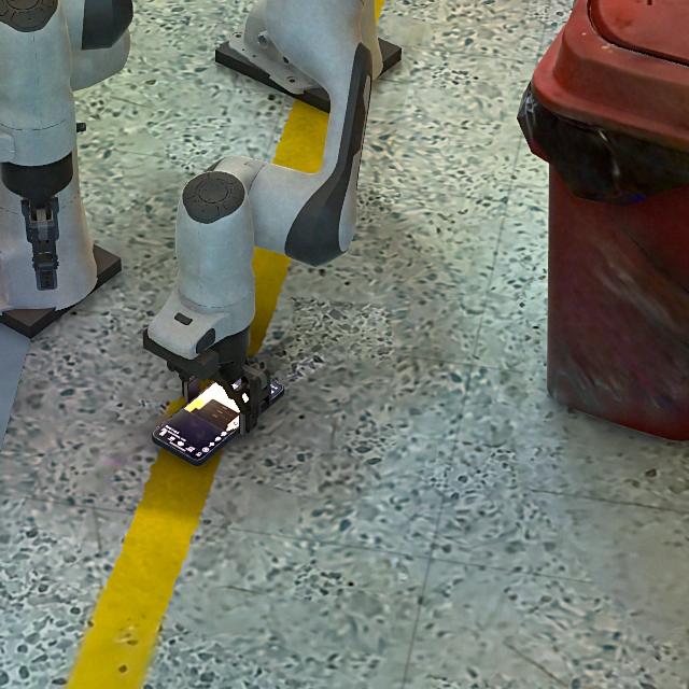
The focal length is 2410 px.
Looking at this photo, what's the depth of the black smartphone at column 208, row 426? Answer: About 2.83 meters.
So how far away from us is the black trash bag at column 636, row 171 in this picture? Answer: About 2.58 meters.
distance from camera to the spot at pixel column 298, row 34? Answer: About 2.72 meters.
